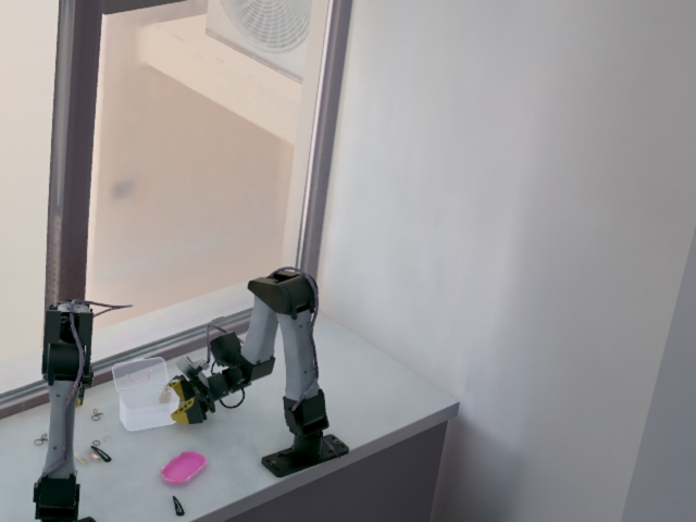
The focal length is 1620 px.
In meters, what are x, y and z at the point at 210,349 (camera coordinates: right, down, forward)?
(-0.304, 0.196, 3.590)

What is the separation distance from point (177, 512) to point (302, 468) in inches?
12.64

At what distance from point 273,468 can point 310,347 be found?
0.898 ft

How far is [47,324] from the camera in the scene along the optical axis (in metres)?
3.105

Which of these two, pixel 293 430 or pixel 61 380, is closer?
pixel 61 380

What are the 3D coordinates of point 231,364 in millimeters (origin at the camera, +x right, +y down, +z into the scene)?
(-259, 230, 3597)

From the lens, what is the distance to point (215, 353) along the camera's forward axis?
143.91 inches

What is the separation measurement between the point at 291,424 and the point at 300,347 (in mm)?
173

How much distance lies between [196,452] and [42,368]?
1.749 feet

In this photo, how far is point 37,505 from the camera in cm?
313.6

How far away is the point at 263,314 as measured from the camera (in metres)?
3.502

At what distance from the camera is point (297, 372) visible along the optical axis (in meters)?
3.466

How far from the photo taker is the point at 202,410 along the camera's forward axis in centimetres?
359.3

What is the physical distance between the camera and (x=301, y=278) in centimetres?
344.8

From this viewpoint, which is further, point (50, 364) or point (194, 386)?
point (194, 386)

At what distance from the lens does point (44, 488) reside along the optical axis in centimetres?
312.3

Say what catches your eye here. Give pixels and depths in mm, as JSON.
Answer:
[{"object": "pink oval plastic lid", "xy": [183, 463], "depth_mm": 3479}, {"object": "clear plastic box", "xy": [134, 381], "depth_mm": 3610}]
